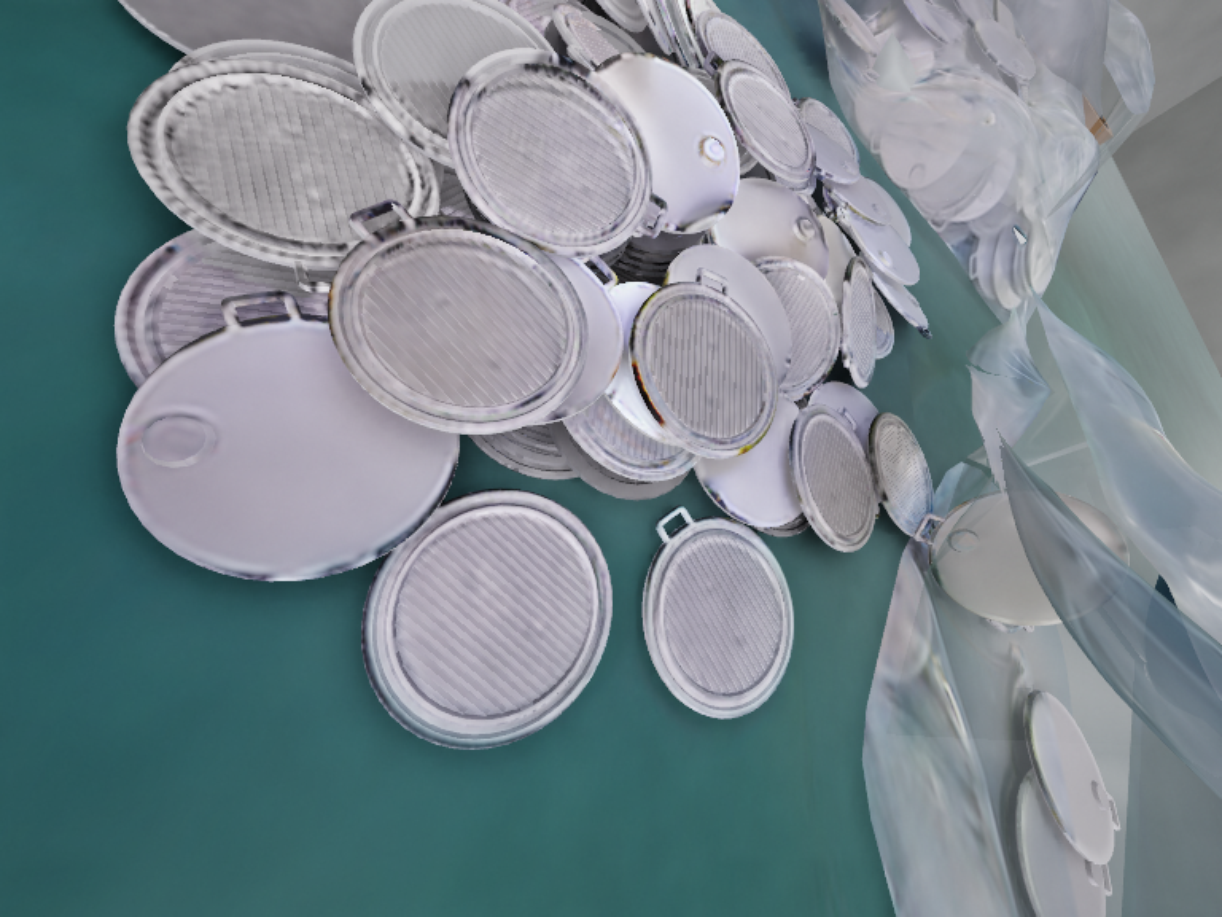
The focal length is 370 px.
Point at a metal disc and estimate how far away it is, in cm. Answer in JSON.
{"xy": [710, 661], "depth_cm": 7.9}
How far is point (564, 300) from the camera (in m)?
0.072
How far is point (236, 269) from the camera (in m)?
0.061
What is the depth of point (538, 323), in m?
0.069
